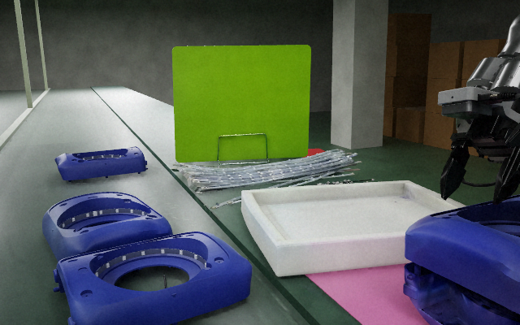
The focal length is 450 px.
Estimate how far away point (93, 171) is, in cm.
118.0
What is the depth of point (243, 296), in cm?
56.3
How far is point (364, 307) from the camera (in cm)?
52.5
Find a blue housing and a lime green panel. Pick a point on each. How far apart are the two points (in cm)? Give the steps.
Blue housing: at (223, 279), depth ≈ 54.4 cm
Lime green panel: at (234, 90), depth ≈ 128.4 cm
Difference in the image plane ≈ 34.9 cm
Depth difference = 128.4 - 54.4 = 74.0 cm
Straight-line distance = sqrt(difference in the image plane^2 + depth difference^2) = sqrt(34.9^2 + 74.0^2) = 81.8 cm
